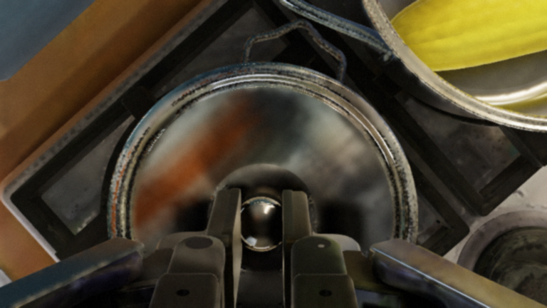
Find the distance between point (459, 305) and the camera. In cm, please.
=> About 12.4cm from the camera.
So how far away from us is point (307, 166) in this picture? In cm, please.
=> Looks like 20.1cm.
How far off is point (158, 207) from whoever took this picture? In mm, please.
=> It's roughly 203mm from the lens.
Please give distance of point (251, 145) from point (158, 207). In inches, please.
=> Estimated: 1.4in.
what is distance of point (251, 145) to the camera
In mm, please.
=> 201mm, roughly.
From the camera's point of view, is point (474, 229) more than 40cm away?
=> No.
